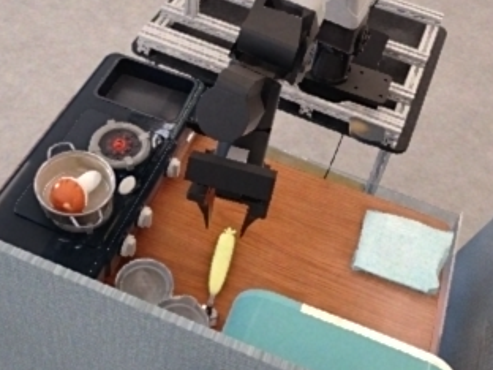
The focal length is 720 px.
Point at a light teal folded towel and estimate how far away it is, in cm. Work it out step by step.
Pixel: (403, 241)
Endpoints: (360, 238), (443, 263)
Span in pixels = √((443 − 360)² + (263 − 238)²) = 87 px
Physical span ≈ 11.1 cm
Distance = focal length × physical span / span in pixels = 720 × 11.1 / 87 = 91.9 cm
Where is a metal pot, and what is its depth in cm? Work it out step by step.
Pixel: (60, 162)
Endpoints: (58, 221), (89, 151)
Span in pixels = √((89 − 58)² + (221 − 151)²) = 77 px
Physical span ≈ 9.9 cm
Distance = focal length × physical span / span in pixels = 720 × 9.9 / 77 = 92.6 cm
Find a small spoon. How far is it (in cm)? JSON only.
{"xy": [217, 277], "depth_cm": 88.2}
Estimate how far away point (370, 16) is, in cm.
137.1
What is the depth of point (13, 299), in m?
0.670
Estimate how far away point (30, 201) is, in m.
0.899
